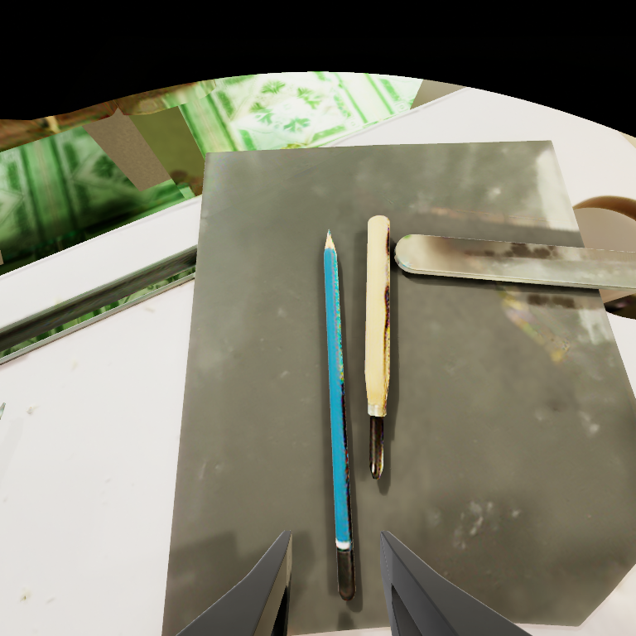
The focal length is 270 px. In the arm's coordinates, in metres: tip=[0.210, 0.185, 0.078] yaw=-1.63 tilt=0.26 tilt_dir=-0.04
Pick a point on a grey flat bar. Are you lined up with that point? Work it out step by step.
Grey flat bar: pixel (450, 260)
Where the gripper would land: (331, 511)
Gap right in the image ~ 0.070 m
Gap up in the image ~ 0.127 m
Image right, in the arm's axes = (cos(yaw), sin(yaw)) = (cos(-1.63), sin(-1.63)) = (-0.059, -0.998)
Image up, in the arm's axes = (-sin(yaw), cos(yaw)) = (0.998, -0.059)
Move = gap right * image right + gap up * image up = 0.070 * (-0.059, -0.998) + 0.127 * (0.998, -0.059) = (0.123, -0.077) m
Target = tip + move = (0.210, 0.185) + (0.123, -0.077) = (0.333, 0.108) m
Length of the move = sqrt(0.123**2 + (-0.077)**2) = 0.145 m
Lined up (within 0.02 m)? 0.145 >= 0.02, so no
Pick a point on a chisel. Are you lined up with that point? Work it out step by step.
Chisel: pixel (378, 305)
Where the gripper would land: (331, 511)
Gap right in the image ~ 0.025 m
Gap up in the image ~ 0.098 m
Image right, in the arm's axes = (cos(yaw), sin(yaw)) = (cos(-1.63), sin(-1.63)) = (-0.059, -0.998)
Image up, in the arm's axes = (-sin(yaw), cos(yaw)) = (0.998, -0.059)
Move = gap right * image right + gap up * image up = 0.025 * (-0.059, -0.998) + 0.098 * (0.998, -0.059) = (0.096, -0.031) m
Target = tip + move = (0.210, 0.185) + (0.096, -0.031) = (0.306, 0.154) m
Length of the move = sqrt(0.096**2 + (-0.031)**2) = 0.101 m
Lined up (within 0.02 m)? 0.101 >= 0.02, so no
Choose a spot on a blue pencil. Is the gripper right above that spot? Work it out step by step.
Blue pencil: pixel (338, 427)
Where the gripper would land: (331, 511)
Gap right in the image ~ 0.004 m
Gap up in the image ~ 0.037 m
Image right, in the arm's axes = (cos(yaw), sin(yaw)) = (cos(-1.63), sin(-1.63)) = (-0.059, -0.998)
Image up, in the arm's axes = (-sin(yaw), cos(yaw)) = (0.998, -0.059)
Move = gap right * image right + gap up * image up = 0.004 * (-0.059, -0.998) + 0.037 * (0.998, -0.059) = (0.037, -0.006) m
Target = tip + move = (0.210, 0.185) + (0.037, -0.006) = (0.247, 0.179) m
Length of the move = sqrt(0.037**2 + (-0.006)**2) = 0.037 m
Lined up (within 0.02 m)? 0.037 >= 0.02, so no
